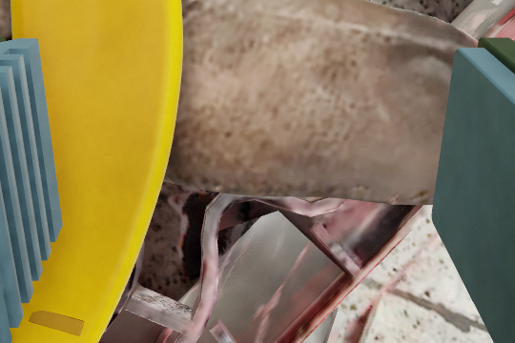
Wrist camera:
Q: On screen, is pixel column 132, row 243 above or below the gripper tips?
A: below
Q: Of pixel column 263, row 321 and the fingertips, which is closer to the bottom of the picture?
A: pixel column 263, row 321
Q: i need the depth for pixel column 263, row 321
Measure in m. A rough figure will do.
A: 0.17 m
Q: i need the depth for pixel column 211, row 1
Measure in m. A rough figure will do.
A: 0.11 m
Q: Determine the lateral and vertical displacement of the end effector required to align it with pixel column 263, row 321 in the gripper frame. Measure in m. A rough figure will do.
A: 0.01 m right, then 0.08 m down
